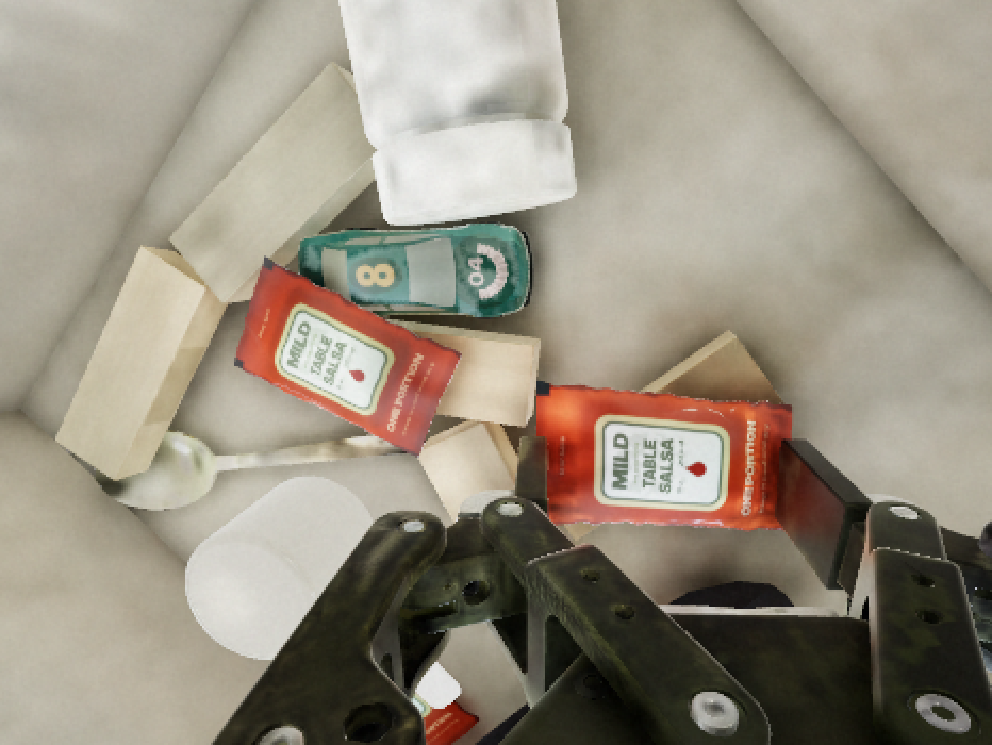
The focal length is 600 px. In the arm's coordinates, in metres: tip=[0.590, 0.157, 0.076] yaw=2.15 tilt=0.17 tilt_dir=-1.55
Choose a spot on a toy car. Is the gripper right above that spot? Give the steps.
Toy car: pixel (386, 279)
Where the gripper would land: (652, 450)
Offset right in the image: about -0.079 m
Offset up in the image: about 0.048 m
Image right, in the arm's axes = (cos(yaw), sin(yaw)) = (cos(2.15), sin(2.15)) = (-0.547, 0.837)
Image up, in the arm's axes = (-sin(yaw), cos(yaw)) = (-0.837, -0.547)
Move = offset right * image right + offset up * image up = -0.079 * (-0.547, 0.837) + 0.048 * (-0.837, -0.547) = (0.003, -0.092) m
Target = tip + move = (0.590, 0.157) + (0.003, -0.092) = (0.593, 0.065) m
Distance to move = sqrt(0.003^2 + (-0.092)^2) = 0.092 m
Lined up (within 0.02 m)? 0.092 >= 0.02, so no
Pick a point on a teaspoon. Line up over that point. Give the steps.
Teaspoon: pixel (182, 479)
Where the gripper would land: (652, 450)
Offset right in the image: about -0.169 m
Offset up in the image: about -0.027 m
Image right, in the arm's axes = (cos(yaw), sin(yaw)) = (cos(2.15), sin(2.15)) = (-0.547, 0.837)
Image up, in the arm's axes = (-sin(yaw), cos(yaw)) = (-0.837, -0.547)
Move = offset right * image right + offset up * image up = -0.169 * (-0.547, 0.837) + (-0.027) * (-0.837, -0.547) = (0.115, -0.127) m
Target = tip + move = (0.590, 0.157) + (0.115, -0.127) = (0.705, 0.030) m
Distance to move = sqrt(0.115^2 + (-0.127)^2) = 0.171 m
Already lined up (within 0.02 m)? 0.171 >= 0.02, so no
